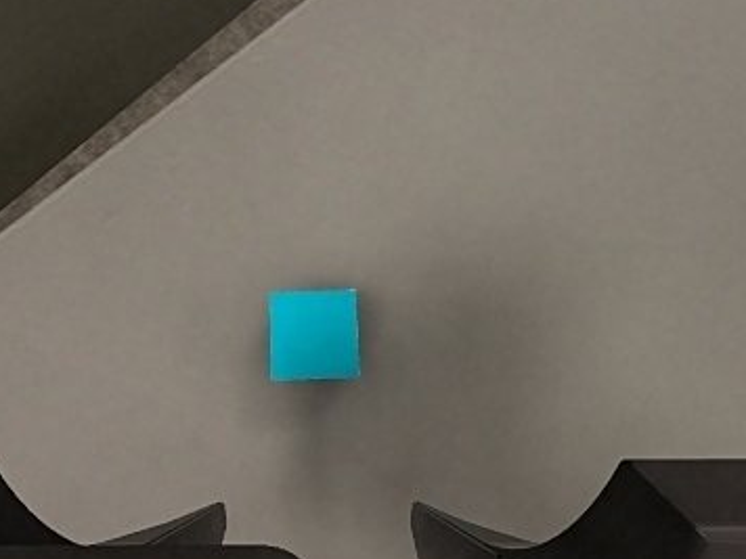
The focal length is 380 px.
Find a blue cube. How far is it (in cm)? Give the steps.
Location: (313, 342)
Edge pixels: (270, 336), (358, 333)
Size in the image = √((358 − 270)² + (336 − 333)²) = 88 px
Physical size ≈ 4.0 cm
Distance = focal length × physical size / size in the image = 380 × 4.0 / 88 = 17.3 cm
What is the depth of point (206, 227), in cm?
22.1
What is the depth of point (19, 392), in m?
0.205
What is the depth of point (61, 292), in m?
0.214
